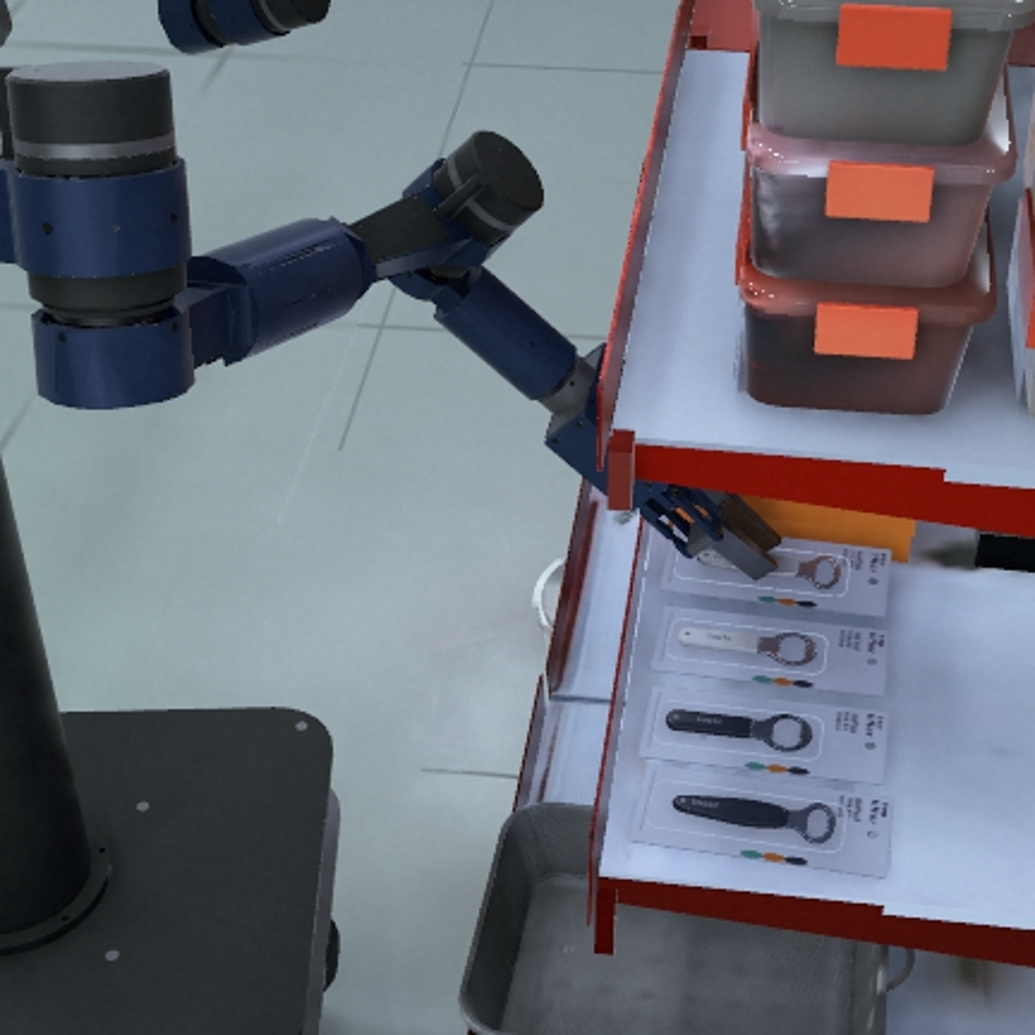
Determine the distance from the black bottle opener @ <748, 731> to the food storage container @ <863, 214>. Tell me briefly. Roughly 459 mm in a straight line.
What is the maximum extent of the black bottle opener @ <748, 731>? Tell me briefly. Looks like 161 mm.
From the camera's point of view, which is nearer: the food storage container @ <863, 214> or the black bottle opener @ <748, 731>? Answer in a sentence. The food storage container is closer.
